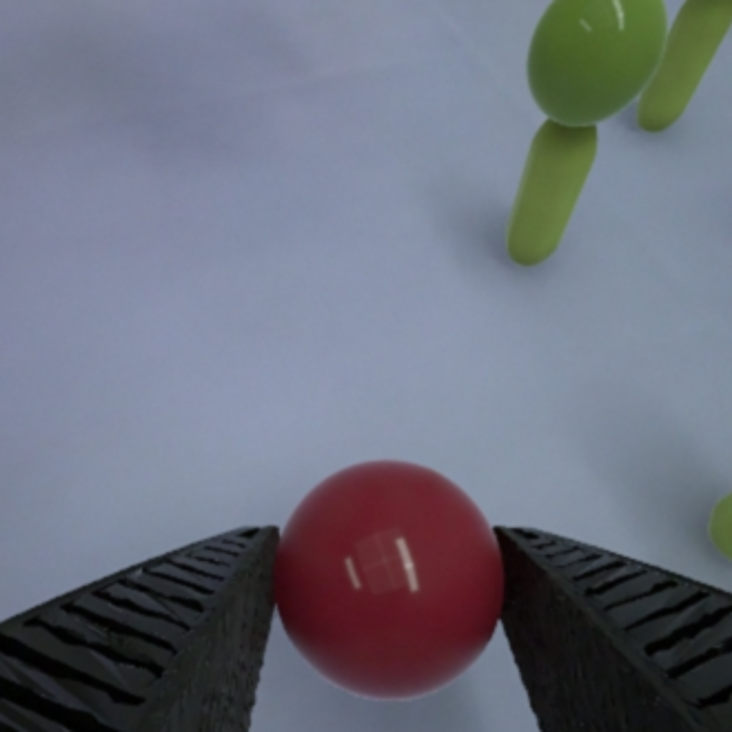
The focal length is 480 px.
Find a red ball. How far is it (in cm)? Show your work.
Position in the image: (407, 560)
Endpoints: (388, 459), (388, 700)
Apparent size = 700 - 459 = 241 px
Physical size: about 3.2 cm
Depth = focal length * physical size / apparent size = 480 * 3.2 / 241 = 6.4 cm
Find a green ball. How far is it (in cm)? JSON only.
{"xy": [619, 36], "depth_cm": 11.8}
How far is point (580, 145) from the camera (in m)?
0.147
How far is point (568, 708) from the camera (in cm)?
5.4
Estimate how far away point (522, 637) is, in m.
0.067
